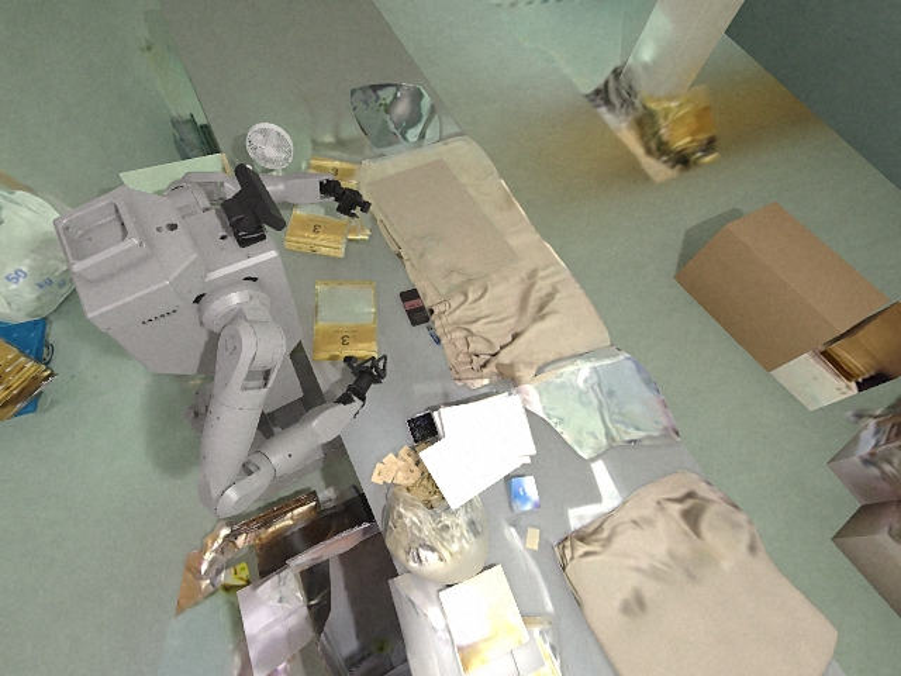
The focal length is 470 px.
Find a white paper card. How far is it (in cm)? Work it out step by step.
Pixel: (486, 457)
Endpoints: (436, 481), (506, 438)
Size in the image = √((506 - 436)² + (481 - 438)²) = 82 px
Physical size ≈ 27.9 cm
Distance from the camera = focal length · physical size / size in the image = 470 · 27.9 / 82 = 159.9 cm
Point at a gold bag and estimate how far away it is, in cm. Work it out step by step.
Pixel: (344, 307)
Endpoints: (314, 320), (376, 320)
Size in the image = 376 - 314 = 62 px
Physical size ≈ 24.2 cm
Distance from the camera = focal length · physical size / size in the image = 470 · 24.2 / 62 = 183.5 cm
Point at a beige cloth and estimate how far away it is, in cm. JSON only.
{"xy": [437, 206], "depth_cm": 215.2}
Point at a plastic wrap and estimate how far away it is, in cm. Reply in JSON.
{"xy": [606, 411], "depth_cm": 181.6}
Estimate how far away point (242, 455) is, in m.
1.120
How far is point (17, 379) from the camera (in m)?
1.996
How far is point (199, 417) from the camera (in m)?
1.639
